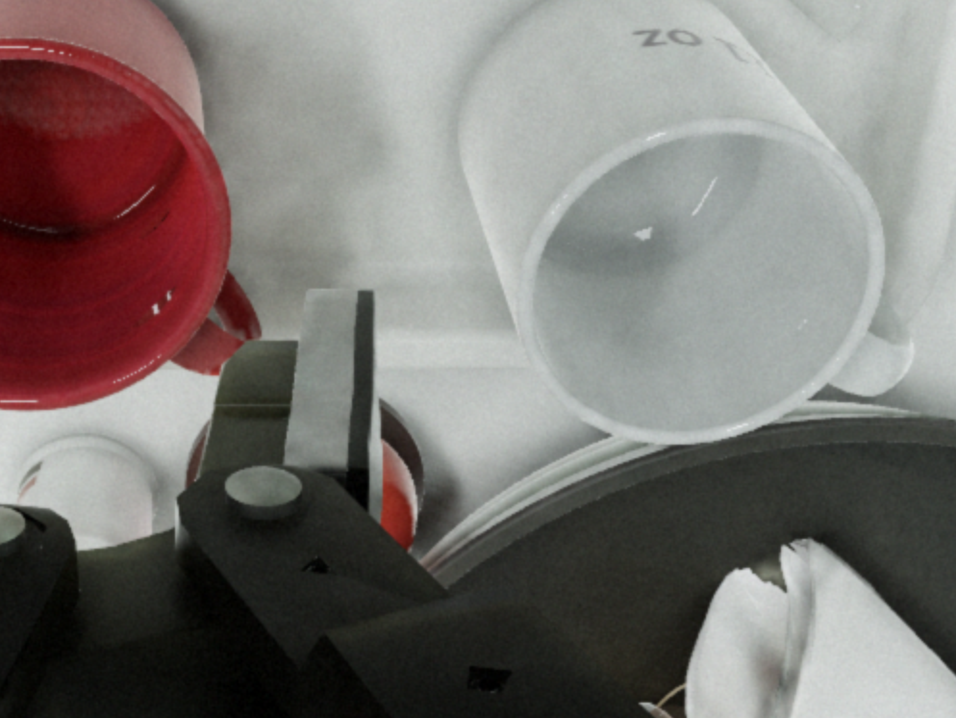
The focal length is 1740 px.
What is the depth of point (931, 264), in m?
0.467
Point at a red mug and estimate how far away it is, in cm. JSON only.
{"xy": [97, 235], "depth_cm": 47.0}
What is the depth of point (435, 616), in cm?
9.7
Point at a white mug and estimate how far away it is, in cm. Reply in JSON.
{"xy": [616, 118], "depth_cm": 37.4}
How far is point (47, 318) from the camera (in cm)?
43.4
